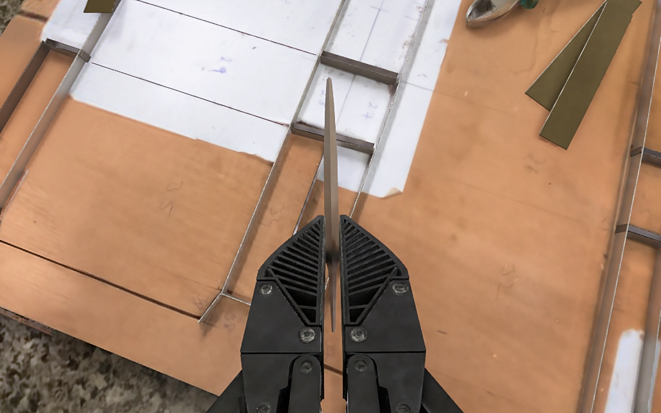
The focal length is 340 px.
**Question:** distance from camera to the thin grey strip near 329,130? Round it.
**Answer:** Its depth is about 7 in.

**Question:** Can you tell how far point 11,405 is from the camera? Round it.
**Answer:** Point 11,405 sits about 9 in away.

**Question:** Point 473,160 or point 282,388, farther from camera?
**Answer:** That's point 473,160.

